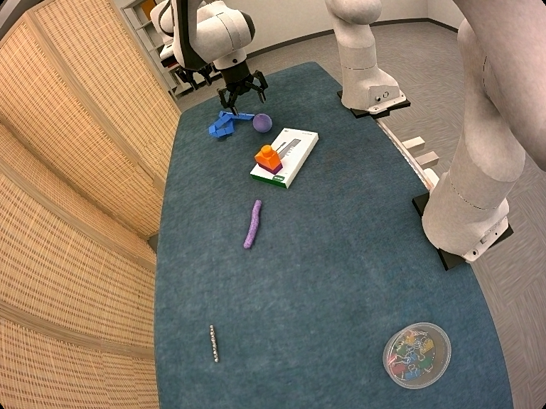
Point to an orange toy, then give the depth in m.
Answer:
(271, 159), 0.542 m

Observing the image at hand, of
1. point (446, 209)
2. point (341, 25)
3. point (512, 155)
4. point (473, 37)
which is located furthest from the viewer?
point (341, 25)

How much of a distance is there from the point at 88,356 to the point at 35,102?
1213 mm

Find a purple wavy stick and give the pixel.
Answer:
[252, 232]

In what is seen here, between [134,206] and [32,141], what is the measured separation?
2.684ft

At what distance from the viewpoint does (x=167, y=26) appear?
43.4cm

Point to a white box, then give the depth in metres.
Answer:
(298, 148), 0.612 metres

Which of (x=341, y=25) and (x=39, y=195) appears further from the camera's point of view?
(x=39, y=195)

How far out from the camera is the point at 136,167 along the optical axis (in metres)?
1.18

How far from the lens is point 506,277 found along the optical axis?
0.76 metres

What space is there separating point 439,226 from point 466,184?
0.12 meters

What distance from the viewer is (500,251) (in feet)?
2.77

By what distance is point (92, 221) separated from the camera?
0.94 meters

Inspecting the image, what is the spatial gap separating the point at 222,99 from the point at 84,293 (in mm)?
986

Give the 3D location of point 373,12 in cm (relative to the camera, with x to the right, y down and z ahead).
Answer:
(22.4, -42.8, 35.9)

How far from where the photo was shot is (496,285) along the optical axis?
2.517 ft

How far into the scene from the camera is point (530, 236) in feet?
2.56

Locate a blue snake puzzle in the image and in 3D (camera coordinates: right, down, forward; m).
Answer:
(227, 118), at (-0.164, -0.309, 0.785)

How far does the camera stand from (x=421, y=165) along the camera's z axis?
53.3cm

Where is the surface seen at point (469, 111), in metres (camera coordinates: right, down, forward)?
(0.254, -0.121, 0.207)

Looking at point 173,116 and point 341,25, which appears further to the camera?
point 173,116
